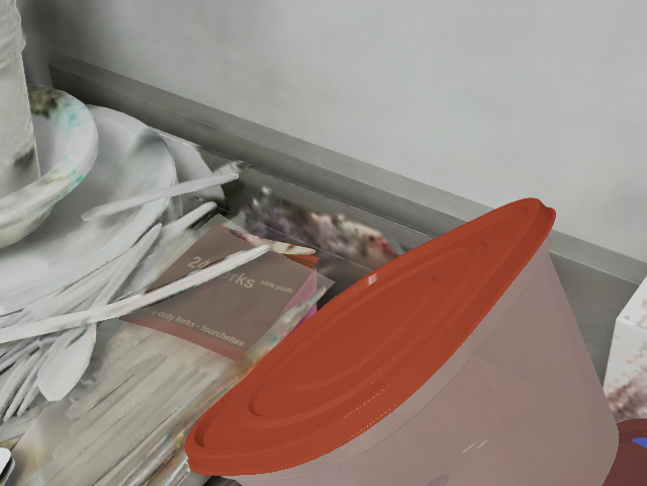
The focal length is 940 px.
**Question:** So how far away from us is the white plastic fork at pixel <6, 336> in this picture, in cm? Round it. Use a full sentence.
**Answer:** The distance between the lens and the white plastic fork at pixel <6, 336> is 44cm.

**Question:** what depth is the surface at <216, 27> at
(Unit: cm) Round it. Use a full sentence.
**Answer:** The range from the camera to the surface at <216, 27> is 58cm.

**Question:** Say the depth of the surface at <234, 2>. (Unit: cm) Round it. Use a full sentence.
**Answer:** The camera sees the surface at <234, 2> at a depth of 56cm.

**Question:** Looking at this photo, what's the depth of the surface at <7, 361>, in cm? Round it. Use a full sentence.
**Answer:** Looking through the camera, the surface at <7, 361> is about 44cm away.

